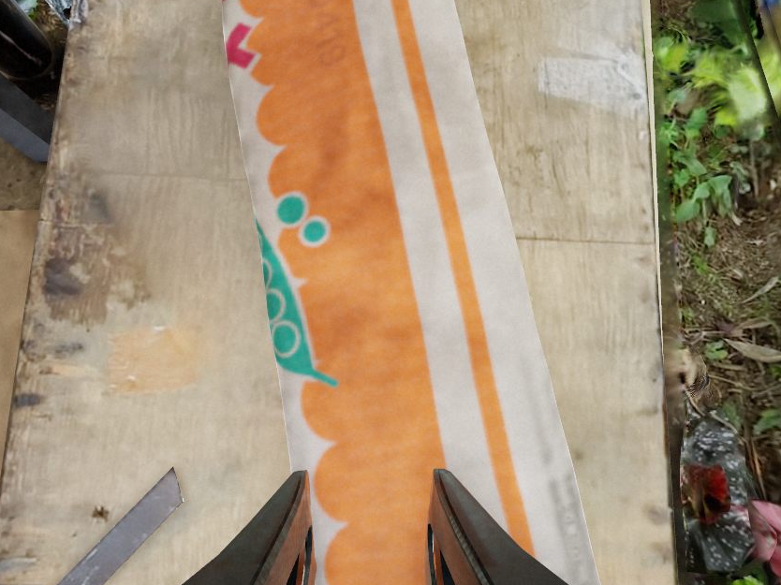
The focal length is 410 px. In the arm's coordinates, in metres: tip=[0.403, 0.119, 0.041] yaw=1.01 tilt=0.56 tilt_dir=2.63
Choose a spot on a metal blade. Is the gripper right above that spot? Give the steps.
Metal blade: pixel (153, 518)
Spot straight below the gripper: (370, 465)
Error right in the image ≈ -0.116 m
Error up in the image ≈ -0.042 m
Image right, in the arm's axes = (cos(yaw), sin(yaw)) = (cos(1.01), sin(1.01)) = (0.532, 0.847)
Image up, in the arm's axes = (-sin(yaw), cos(yaw)) = (-0.847, 0.532)
Move = error right × image right + error up × image up = -0.116 × (0.532, 0.847) + (-0.042) × (-0.847, 0.532) = (-0.026, -0.121) m
Target = tip + move = (0.403, 0.119) + (-0.026, -0.121) = (0.377, -0.002) m
Distance to move = √((-0.026)² + (-0.121)²) = 0.124 m
Lined up (within 0.02 m)? 0.124 ≥ 0.02, so no
